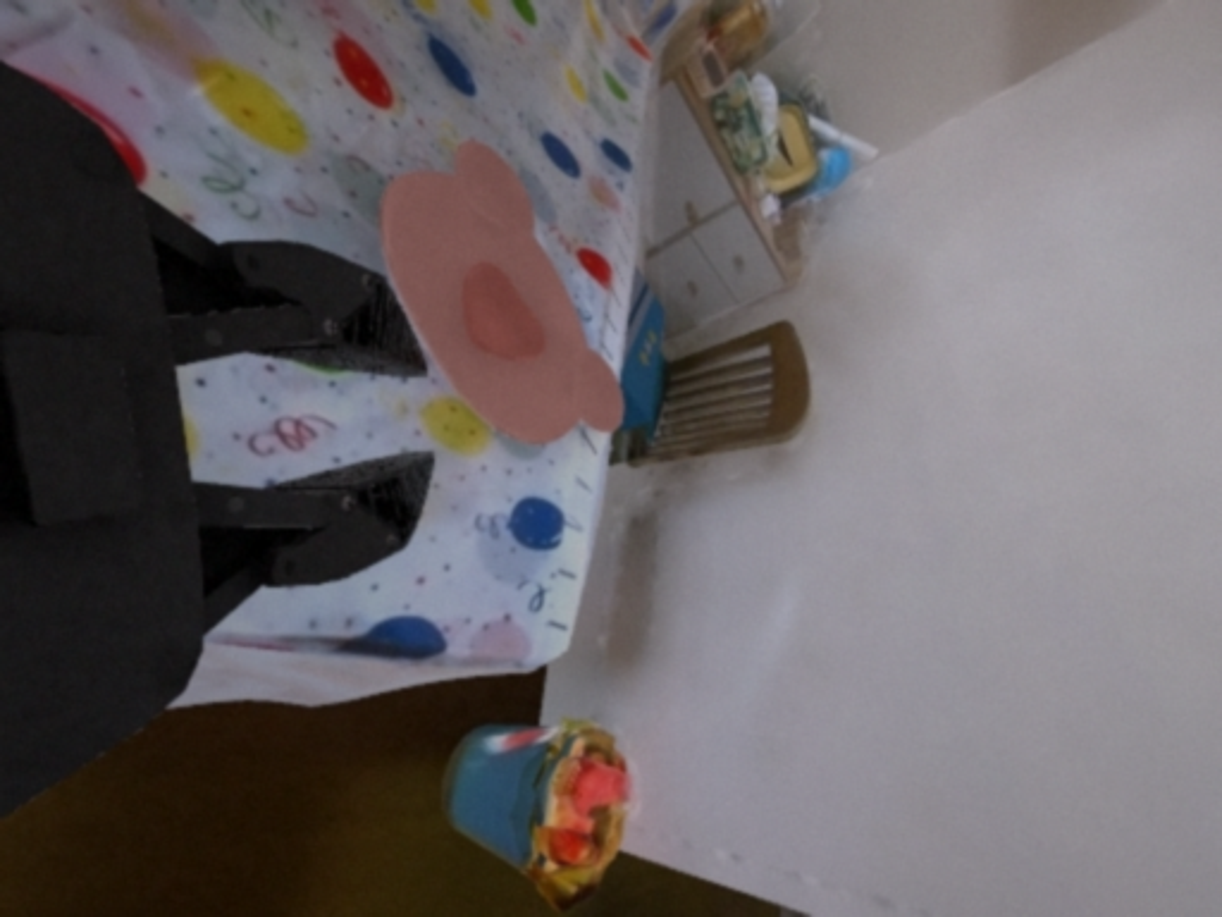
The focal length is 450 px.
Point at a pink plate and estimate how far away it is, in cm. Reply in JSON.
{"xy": [562, 390], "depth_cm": 37.3}
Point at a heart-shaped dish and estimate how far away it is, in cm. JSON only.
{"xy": [490, 306], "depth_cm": 33.7}
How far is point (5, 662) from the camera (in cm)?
4.7
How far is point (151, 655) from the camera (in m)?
0.06
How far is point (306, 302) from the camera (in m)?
0.11
